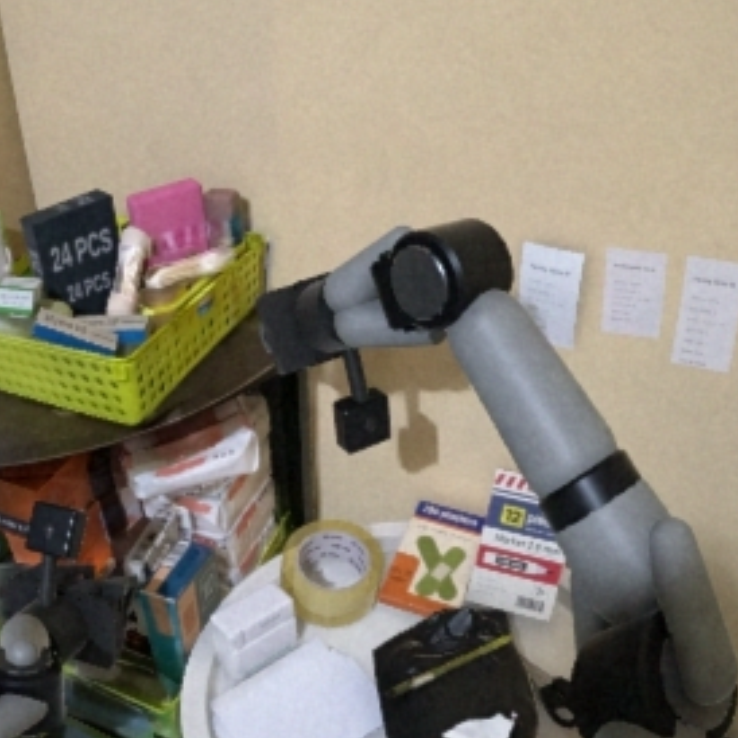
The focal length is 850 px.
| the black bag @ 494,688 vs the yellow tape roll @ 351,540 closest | the black bag |
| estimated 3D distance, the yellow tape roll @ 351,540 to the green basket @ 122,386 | 331 mm |
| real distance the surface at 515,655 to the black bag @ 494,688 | 57 mm |
